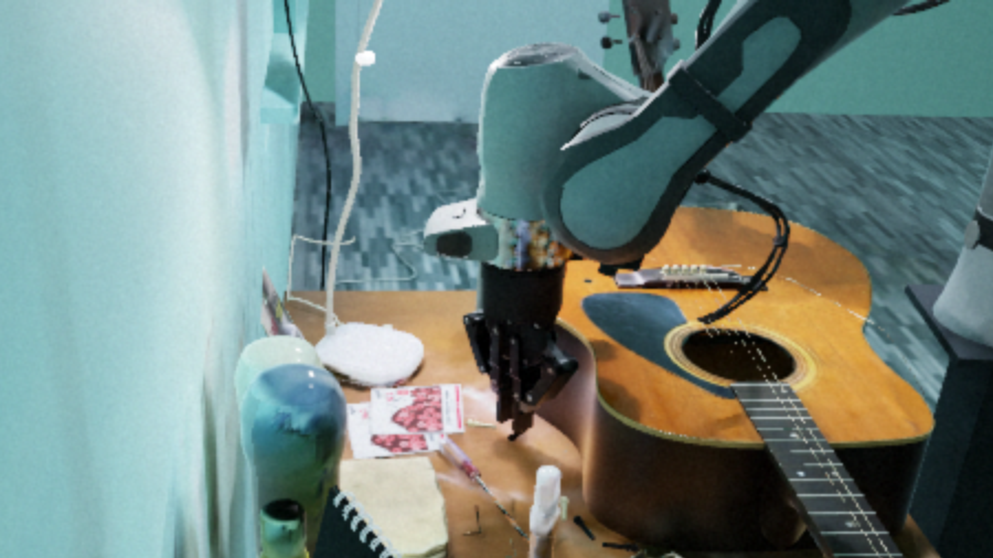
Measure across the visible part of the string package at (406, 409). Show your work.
Actual size ≈ 9.2 cm
Endpoints: (371, 409), (463, 409)
Apparent size = 463 − 371 = 92 px
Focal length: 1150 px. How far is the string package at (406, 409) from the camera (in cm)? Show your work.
Distance from the camera = focal length × actual size ÷ apparent size = 1150 × 9.2 ÷ 92 = 115.0 cm
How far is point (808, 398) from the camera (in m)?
0.98
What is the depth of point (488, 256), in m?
0.97
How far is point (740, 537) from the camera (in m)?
0.96
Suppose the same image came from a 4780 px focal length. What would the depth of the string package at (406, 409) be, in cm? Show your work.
Distance from the camera = focal length × actual size ÷ apparent size = 4780 × 9.2 ÷ 92 = 478.0 cm
